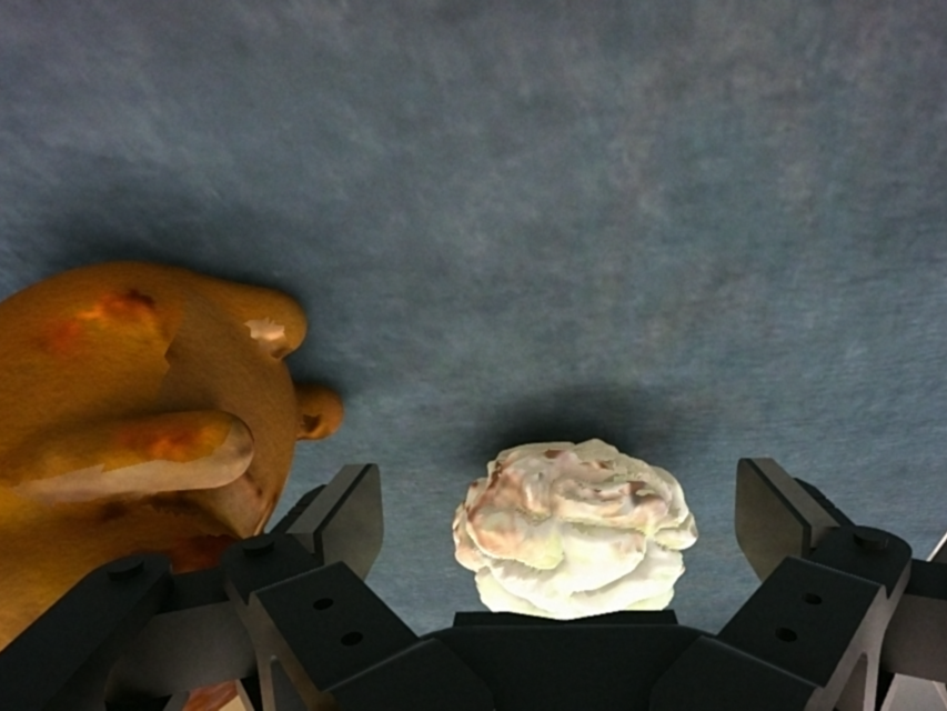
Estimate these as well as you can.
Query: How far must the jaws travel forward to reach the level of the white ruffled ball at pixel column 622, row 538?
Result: Approximately 10.8 cm.
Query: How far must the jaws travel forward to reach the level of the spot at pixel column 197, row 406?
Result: Approximately 5.8 cm.
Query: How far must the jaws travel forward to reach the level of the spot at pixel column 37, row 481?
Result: Approximately 1.9 cm.
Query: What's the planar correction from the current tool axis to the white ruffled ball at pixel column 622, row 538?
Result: Shift 3.1 cm right and 7.1 cm down.
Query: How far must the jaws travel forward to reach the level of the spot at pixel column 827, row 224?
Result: Approximately 9.5 cm.
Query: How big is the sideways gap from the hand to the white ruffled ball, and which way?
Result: Around 3.1 cm right.
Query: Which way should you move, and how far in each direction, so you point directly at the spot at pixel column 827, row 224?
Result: Just 10.4 cm right and 6.6 cm up.
